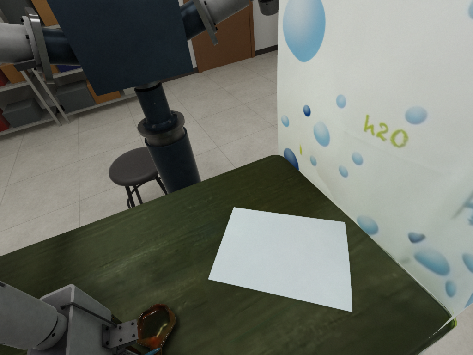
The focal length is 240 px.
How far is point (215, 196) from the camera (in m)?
0.713
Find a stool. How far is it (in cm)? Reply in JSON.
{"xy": [135, 160], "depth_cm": 136.8}
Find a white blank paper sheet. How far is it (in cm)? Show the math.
Location: (293, 258)
Endpoints: (222, 238), (349, 267)
Apparent size = sqrt((349 - 222)**2 + (267 - 238)**2) = 130 px
Physical size ~ 29.7 cm
Distance from the camera = focal length * physical size / apparent size = 240 * 29.7 / 130 = 54.8 cm
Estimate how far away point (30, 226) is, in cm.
171.5
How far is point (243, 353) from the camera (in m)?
0.426
